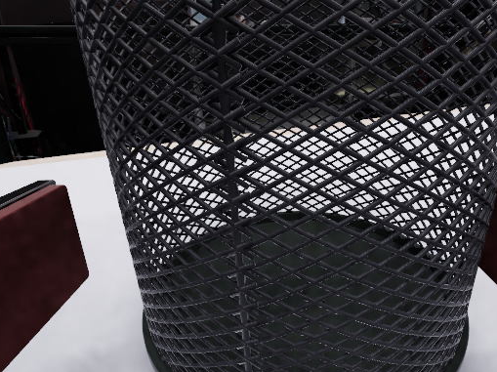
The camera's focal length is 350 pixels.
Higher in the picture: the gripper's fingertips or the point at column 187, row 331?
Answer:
The gripper's fingertips are higher in the picture.
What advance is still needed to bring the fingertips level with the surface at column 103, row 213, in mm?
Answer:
Close to 71mm.
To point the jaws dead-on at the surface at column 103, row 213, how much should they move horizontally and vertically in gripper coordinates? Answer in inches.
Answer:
In the gripper's own frame, pointing the fingers straight at the surface at column 103, row 213 calls for a shift of 3in to the left and 1in down.
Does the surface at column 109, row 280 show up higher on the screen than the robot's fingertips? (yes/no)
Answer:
No.
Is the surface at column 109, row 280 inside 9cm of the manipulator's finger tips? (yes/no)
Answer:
Yes
